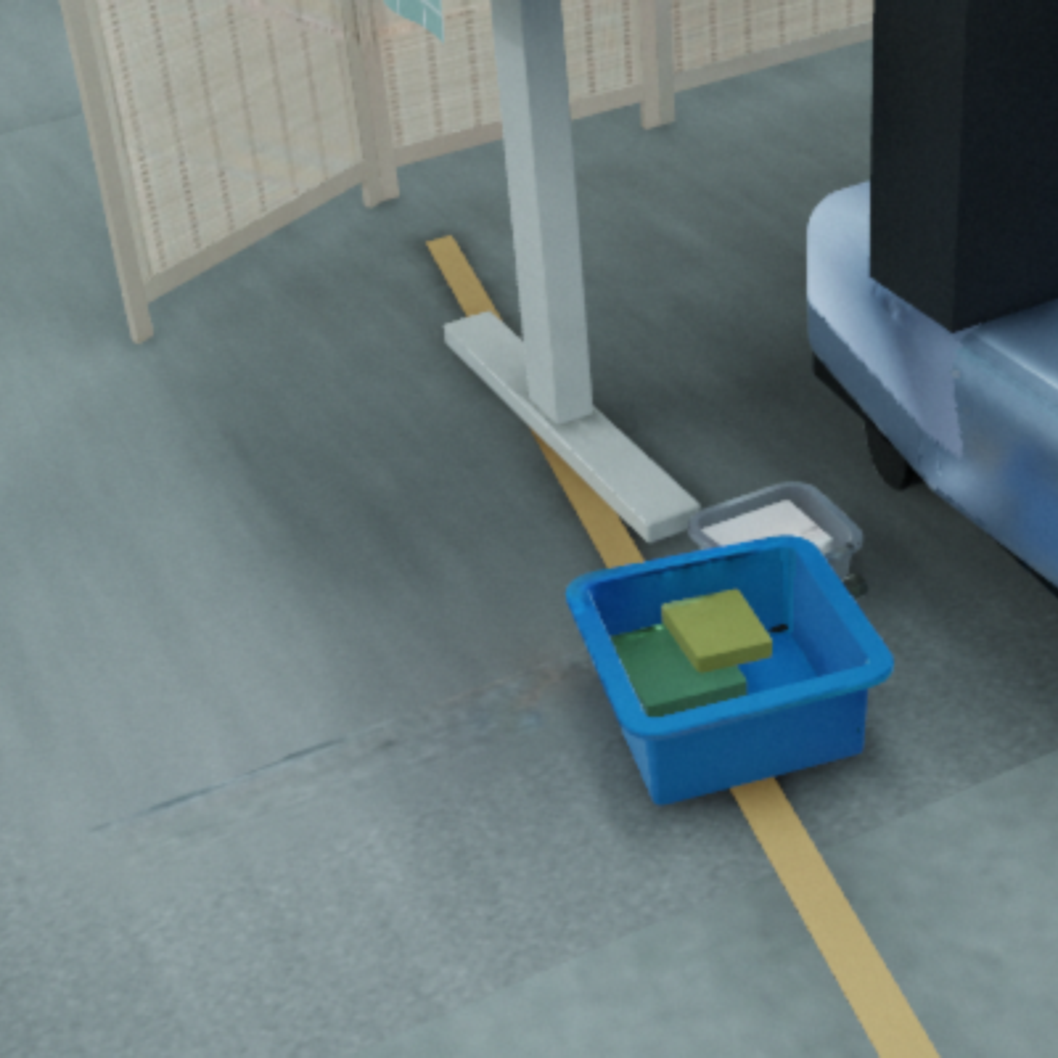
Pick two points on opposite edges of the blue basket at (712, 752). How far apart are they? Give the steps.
True span ~ 26.5 cm
Opposite edges: (606, 694), (872, 624)
Span in the image = sqrt((872 - 606)**2 + (694 - 624)**2) = 275 px
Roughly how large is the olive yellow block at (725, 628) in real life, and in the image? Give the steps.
True span ~ 8.4 cm
Opposite edges: (675, 639), (759, 621)
Span in the image = sqrt((759 - 675)**2 + (639 - 621)**2) = 86 px
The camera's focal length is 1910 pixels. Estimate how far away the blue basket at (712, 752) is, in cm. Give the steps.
Depth = focal length * true span / span in the image = 1910 * 26.5 / 275 = 184.1 cm
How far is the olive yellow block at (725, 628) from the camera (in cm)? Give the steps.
Depth = focal length * true span / span in the image = 1910 * 8.4 / 86 = 186.6 cm
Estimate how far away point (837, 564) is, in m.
2.024
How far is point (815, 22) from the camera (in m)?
3.140
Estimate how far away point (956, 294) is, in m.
1.775
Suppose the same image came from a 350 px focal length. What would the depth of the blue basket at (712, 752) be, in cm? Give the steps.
Depth = focal length * true span / span in the image = 350 * 26.5 / 275 = 33.7 cm
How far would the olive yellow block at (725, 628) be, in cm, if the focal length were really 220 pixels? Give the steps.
Depth = focal length * true span / span in the image = 220 * 8.4 / 86 = 21.5 cm
